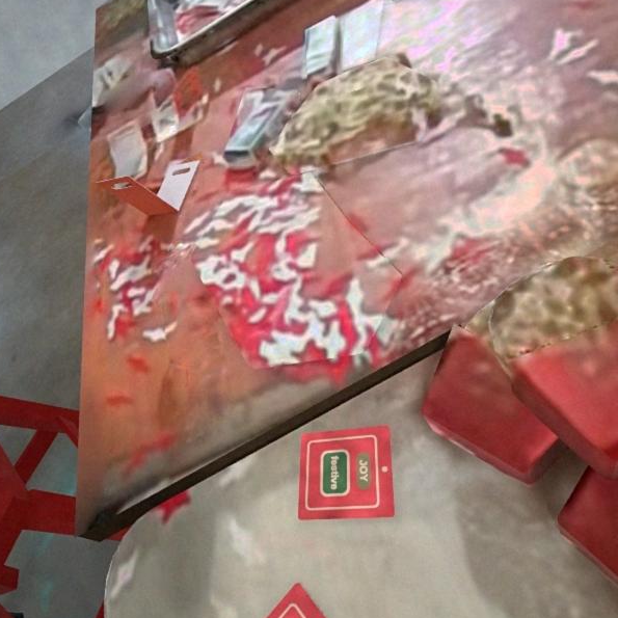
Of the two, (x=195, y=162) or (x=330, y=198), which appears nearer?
(x=330, y=198)

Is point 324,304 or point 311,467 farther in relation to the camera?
point 324,304

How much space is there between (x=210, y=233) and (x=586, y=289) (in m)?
0.31

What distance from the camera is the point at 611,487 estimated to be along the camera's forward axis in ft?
0.71

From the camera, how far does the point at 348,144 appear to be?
0.42 metres

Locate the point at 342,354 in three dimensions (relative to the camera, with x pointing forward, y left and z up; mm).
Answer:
(332, -21, -29)

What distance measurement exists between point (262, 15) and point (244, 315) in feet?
1.57

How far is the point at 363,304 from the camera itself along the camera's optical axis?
34.2 centimetres

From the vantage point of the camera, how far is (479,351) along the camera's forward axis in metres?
0.27

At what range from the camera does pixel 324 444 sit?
0.31 m

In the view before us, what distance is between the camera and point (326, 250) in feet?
1.24

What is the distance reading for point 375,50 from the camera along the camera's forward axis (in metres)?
0.51

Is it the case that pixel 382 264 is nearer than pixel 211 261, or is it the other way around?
pixel 382 264

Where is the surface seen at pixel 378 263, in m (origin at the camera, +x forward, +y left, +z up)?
(0.355, -0.048, 0.032)

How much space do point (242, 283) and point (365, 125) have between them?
0.17 meters

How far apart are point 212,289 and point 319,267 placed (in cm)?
9.7

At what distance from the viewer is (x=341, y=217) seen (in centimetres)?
39.5
